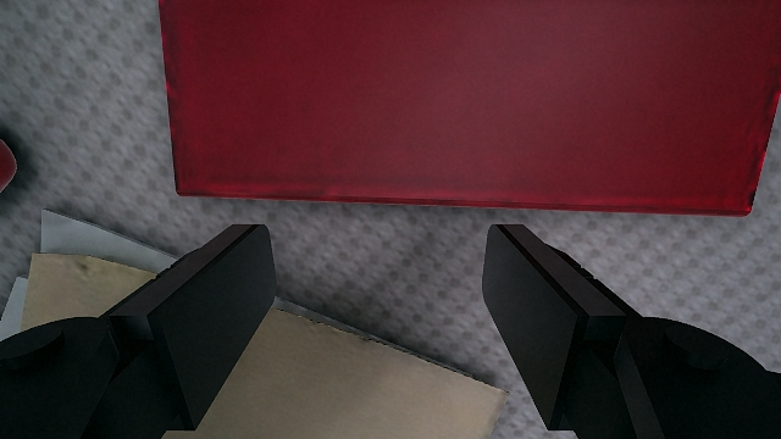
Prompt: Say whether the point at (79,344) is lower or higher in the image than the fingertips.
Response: lower

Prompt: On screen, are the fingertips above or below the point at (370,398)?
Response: above

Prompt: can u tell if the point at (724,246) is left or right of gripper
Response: right

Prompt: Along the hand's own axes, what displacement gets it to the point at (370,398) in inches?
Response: left 0.2 / down 3.1 / forward 1.0

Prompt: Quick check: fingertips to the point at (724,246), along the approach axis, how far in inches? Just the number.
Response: 1.9

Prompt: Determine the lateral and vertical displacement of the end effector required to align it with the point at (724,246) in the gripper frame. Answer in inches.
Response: right 5.6 / down 0.7

